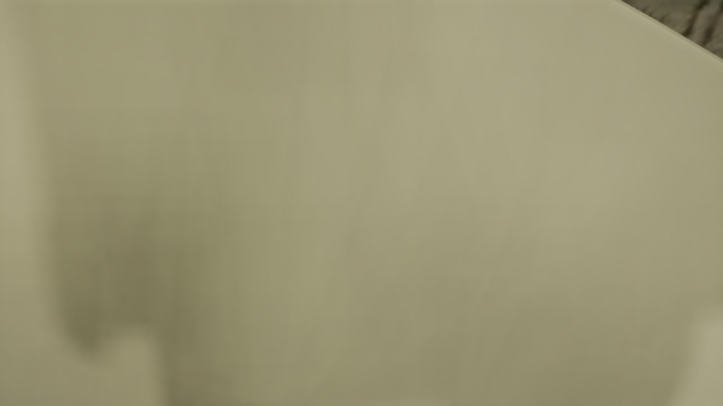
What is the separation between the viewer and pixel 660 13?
0.688 metres

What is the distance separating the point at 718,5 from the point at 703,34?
27mm

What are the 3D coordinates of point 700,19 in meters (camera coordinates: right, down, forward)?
(0.305, -0.166, 0.692)

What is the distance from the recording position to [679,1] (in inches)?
26.97

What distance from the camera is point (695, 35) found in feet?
2.286

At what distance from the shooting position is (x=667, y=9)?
687 mm

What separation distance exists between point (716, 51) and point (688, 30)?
34 millimetres

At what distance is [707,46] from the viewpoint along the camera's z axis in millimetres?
701

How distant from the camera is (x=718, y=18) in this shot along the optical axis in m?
0.692

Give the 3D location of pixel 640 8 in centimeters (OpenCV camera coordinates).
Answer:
(24.9, -17.4, 68.6)

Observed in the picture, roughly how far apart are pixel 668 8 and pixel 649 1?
0.019 m

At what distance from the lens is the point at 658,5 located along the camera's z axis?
686 mm

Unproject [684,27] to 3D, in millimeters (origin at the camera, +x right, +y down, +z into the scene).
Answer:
(292, -158, 694)

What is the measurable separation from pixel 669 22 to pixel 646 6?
0.027 meters

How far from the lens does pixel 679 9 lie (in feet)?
2.257

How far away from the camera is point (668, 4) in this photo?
686 mm
